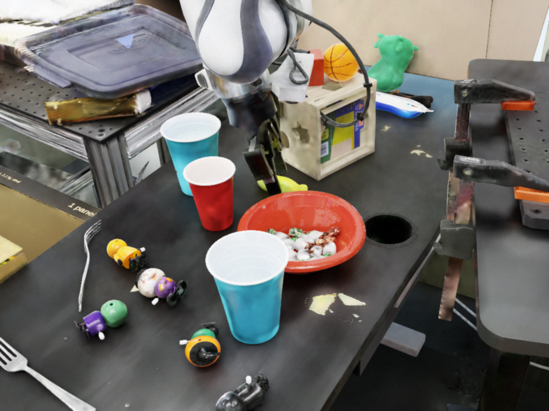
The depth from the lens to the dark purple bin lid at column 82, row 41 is one hundred eighteen centimetres.
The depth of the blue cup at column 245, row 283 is sixty-six centimetres.
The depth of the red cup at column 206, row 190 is eighty-seven centimetres.
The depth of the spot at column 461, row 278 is one hundred seventy-eight centimetres.
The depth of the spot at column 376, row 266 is eighty-five centimetres.
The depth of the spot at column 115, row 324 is seventy-seven centimetres.
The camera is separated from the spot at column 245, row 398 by sixty-five centimetres.
